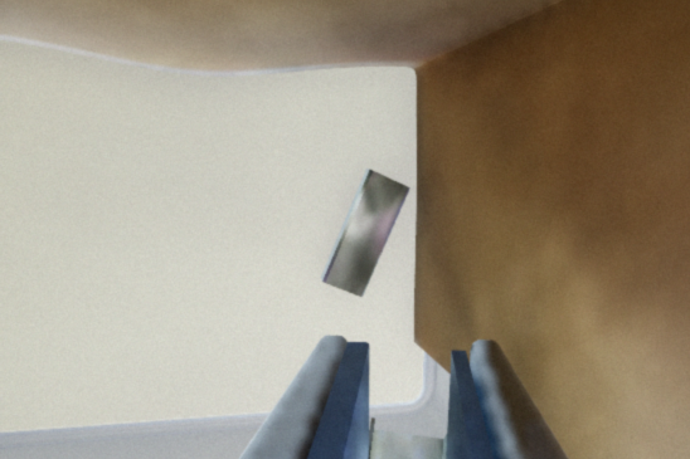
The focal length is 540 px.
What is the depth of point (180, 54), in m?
0.114
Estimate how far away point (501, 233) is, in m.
0.111
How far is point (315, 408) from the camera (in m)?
0.054
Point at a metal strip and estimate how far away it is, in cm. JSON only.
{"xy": [374, 224], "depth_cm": 15.1}
